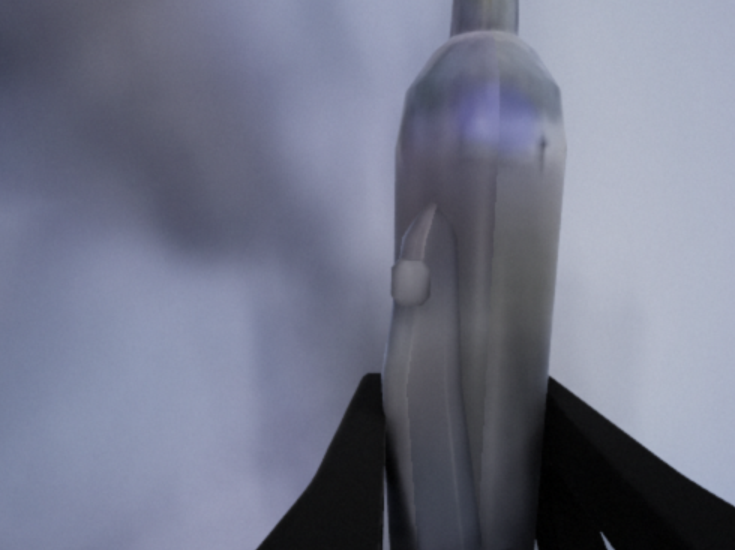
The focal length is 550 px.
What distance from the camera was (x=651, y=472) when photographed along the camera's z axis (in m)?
0.060

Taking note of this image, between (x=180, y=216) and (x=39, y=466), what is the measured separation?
0.277 ft

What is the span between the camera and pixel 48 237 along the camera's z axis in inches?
5.84

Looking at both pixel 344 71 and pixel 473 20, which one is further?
pixel 344 71

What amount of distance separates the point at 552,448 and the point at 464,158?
1.74 inches

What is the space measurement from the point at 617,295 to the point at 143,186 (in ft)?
0.432

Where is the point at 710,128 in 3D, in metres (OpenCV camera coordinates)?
(0.090, -0.038, 0.142)

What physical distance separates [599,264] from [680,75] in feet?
0.172

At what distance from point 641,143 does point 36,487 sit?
19.4 centimetres

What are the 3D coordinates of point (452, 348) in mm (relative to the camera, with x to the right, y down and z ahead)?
(11, 10, 73)

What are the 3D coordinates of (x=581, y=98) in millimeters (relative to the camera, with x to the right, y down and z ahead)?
(56, -46, 142)

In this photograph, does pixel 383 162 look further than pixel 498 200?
Yes

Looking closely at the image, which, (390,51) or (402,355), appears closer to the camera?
(402,355)

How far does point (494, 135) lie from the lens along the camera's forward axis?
7.0 cm

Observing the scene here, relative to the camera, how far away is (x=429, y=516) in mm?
74

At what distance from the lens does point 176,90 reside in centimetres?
14.3

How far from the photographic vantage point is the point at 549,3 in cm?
13.9

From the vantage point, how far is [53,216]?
0.484 ft

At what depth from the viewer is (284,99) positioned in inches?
5.62

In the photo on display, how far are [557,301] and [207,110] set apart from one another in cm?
10.7

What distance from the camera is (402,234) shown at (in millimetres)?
79
